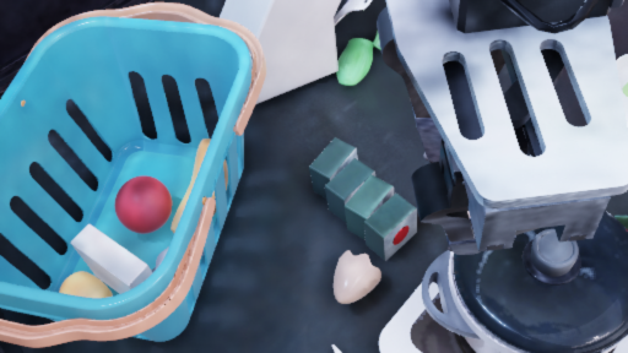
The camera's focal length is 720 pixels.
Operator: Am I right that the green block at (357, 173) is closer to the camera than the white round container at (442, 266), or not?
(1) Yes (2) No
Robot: 2
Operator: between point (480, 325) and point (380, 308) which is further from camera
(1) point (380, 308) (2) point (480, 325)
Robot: 1
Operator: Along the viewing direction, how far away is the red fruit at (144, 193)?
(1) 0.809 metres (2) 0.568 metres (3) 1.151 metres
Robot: 2
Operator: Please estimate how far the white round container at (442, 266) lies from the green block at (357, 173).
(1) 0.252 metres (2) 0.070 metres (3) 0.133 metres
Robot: 3
